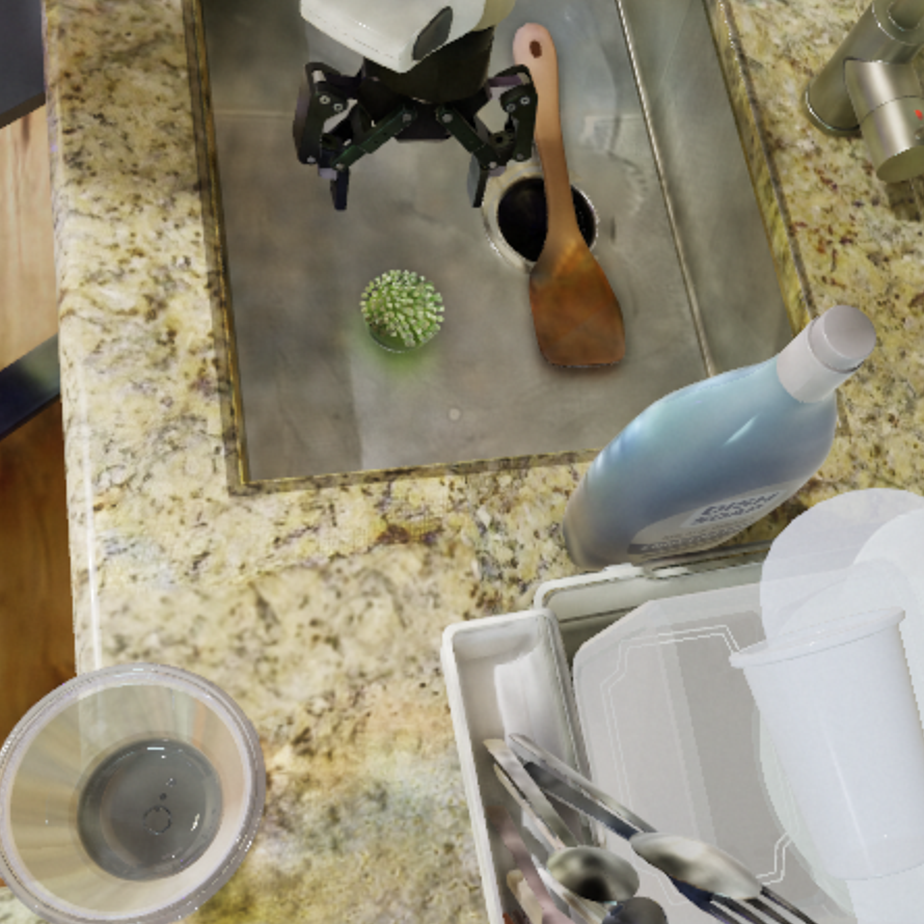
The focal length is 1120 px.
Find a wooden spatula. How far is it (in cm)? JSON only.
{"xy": [567, 275], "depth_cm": 93.6}
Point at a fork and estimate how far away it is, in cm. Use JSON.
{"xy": [698, 900], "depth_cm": 43.6}
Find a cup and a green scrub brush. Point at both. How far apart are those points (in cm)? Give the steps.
Cup: at (856, 682), depth ≈ 43.5 cm
Green scrub brush: at (405, 329), depth ≈ 84.3 cm
Difference in the image plane ≈ 30.0 cm
Depth difference = 84.3 - 43.5 = 40.8 cm
Total distance = √(difference in the image plane² + depth difference²) = √(30.0² + 40.8²) = 50.6 cm
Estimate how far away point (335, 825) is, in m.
0.60
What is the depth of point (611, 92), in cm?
102.1
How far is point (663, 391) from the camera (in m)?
0.93
